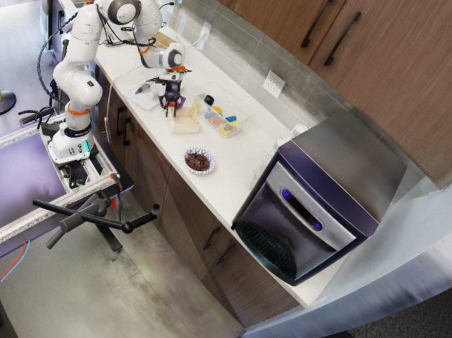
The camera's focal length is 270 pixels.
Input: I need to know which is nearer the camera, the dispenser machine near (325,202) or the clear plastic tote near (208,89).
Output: the dispenser machine
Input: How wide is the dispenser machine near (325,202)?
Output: 1.2 ft
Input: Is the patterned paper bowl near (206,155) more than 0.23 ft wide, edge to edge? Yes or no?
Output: yes
